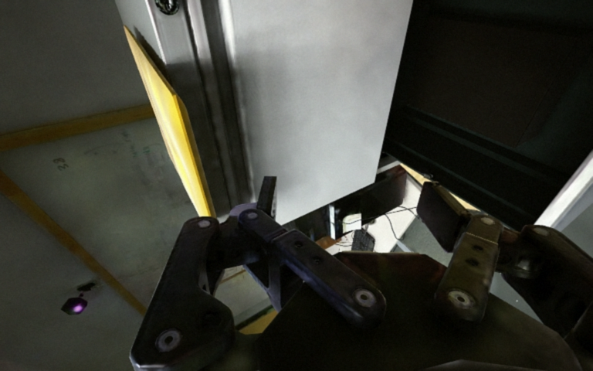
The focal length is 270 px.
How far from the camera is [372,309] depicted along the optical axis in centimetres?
6.9

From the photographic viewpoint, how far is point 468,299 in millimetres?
73

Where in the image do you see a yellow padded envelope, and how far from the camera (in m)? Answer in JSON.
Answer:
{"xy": [167, 104], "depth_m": 0.218}

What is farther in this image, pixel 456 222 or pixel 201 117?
pixel 201 117

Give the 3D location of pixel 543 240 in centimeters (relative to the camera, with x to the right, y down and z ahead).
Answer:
(9.4, 2.1, 10.4)

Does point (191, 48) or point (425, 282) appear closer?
point (425, 282)

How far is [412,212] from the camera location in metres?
1.223

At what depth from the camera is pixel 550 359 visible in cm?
6.6

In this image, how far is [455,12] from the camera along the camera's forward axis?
58.1cm

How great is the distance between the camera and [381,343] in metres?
0.068

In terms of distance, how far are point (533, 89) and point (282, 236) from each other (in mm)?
558

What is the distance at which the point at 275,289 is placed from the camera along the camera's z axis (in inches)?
3.99

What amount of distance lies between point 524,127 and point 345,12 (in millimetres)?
388

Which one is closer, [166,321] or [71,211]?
[166,321]

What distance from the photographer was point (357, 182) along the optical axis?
0.529 metres

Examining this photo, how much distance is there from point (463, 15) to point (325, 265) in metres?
0.687

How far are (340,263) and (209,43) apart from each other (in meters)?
0.275

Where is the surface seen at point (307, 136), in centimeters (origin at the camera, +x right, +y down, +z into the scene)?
(1.6, -7.2, 39.5)
